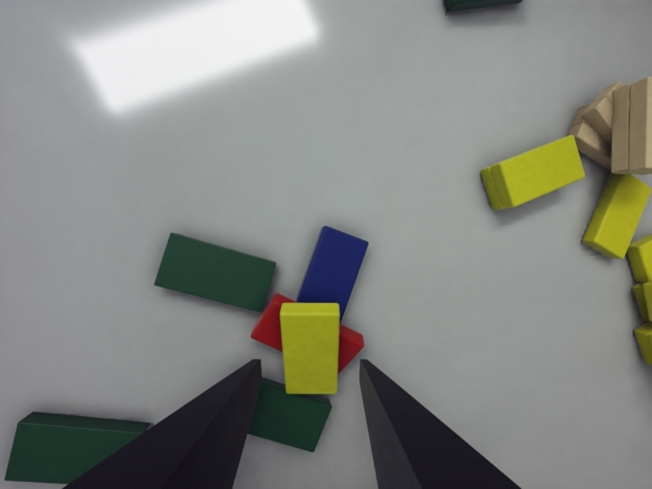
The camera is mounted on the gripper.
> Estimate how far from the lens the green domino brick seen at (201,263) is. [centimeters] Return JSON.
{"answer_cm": 11.4}
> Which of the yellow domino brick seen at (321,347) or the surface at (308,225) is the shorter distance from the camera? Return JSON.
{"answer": "yellow domino brick seen at (321,347)"}
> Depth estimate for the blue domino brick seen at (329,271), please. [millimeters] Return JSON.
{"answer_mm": 124}
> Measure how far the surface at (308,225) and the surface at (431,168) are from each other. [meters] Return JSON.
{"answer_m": 0.066}
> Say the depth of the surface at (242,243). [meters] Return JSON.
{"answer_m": 0.125}
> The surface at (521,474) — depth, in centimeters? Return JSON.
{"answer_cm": 15.2}
